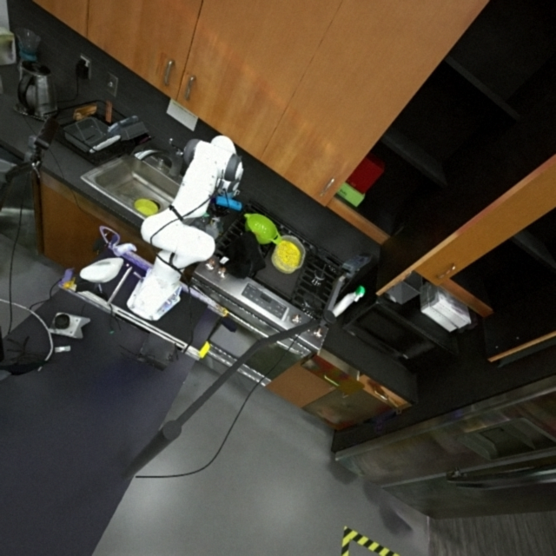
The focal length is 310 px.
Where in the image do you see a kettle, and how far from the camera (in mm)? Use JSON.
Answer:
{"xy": [33, 95], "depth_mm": 1535}

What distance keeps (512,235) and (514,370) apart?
1.965 ft

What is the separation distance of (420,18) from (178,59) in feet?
3.09

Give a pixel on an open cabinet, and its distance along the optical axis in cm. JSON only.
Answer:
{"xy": [538, 133], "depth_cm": 94.6}

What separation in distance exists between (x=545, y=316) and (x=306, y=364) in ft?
3.68

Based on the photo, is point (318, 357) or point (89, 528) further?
point (318, 357)

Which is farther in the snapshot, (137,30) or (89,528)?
(137,30)

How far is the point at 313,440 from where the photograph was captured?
2268 mm

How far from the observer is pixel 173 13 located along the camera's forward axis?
1200 millimetres

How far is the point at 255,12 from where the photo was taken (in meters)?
1.12

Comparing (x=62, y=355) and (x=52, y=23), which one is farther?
(x=52, y=23)

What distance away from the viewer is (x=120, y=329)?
3.851ft

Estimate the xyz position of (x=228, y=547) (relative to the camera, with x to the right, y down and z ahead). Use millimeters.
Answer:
(-272, 1467, 1666)

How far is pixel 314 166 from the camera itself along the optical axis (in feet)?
4.63

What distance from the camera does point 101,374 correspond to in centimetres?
105.9

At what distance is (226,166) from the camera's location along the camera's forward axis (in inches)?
43.96

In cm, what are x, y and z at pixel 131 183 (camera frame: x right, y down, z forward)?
(-88.6, -57.0, 185.3)

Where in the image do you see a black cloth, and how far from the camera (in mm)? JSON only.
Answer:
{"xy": [249, 261], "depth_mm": 1497}

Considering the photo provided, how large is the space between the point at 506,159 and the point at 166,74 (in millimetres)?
1362

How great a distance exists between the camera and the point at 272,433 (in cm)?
214.6
